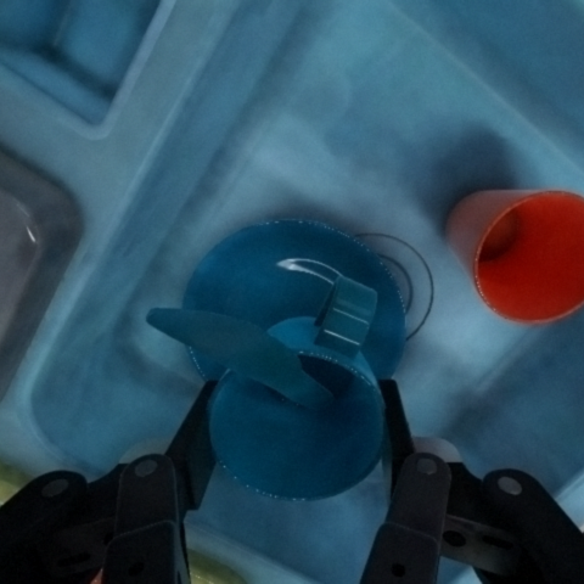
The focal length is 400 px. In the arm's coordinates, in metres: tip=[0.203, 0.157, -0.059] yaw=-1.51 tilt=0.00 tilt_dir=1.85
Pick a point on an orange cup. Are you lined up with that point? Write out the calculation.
Orange cup: at (511, 271)
Where the gripper would land: (304, 390)
Gap right in the image ~ 0.082 m
Gap up in the image ~ 0.041 m
Image right, in the arm's axes = (cos(yaw), sin(yaw)) = (cos(-1.51), sin(-1.51)) = (0.061, -0.998)
Image up, in the arm's axes = (-sin(yaw), cos(yaw)) = (0.998, 0.061)
Move = gap right * image right + gap up * image up = 0.082 * (0.061, -0.998) + 0.041 * (0.998, 0.061) = (0.046, -0.079) m
Goal = tip + move = (0.203, 0.157) + (0.046, -0.079) = (0.249, 0.078) m
Distance to move = sqrt(0.046**2 + (-0.079)**2) = 0.091 m
Lined up (within 0.02 m)? 0.091 >= 0.02, so no
